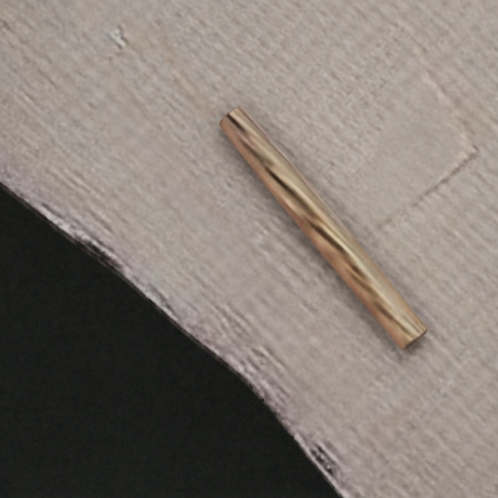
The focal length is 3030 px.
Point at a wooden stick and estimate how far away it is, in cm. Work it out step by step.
Pixel: (234, 125)
Opposite edges: (228, 113), (417, 340)
Apparent size = √((417 − 228)² + (340 − 113)²) = 295 px
Actual size ≈ 17.1 cm
Distance = focal length × actual size / apparent size = 3030 × 17.1 / 295 = 175.6 cm
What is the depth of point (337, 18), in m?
1.783
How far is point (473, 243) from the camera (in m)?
1.758
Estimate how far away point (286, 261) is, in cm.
175.7
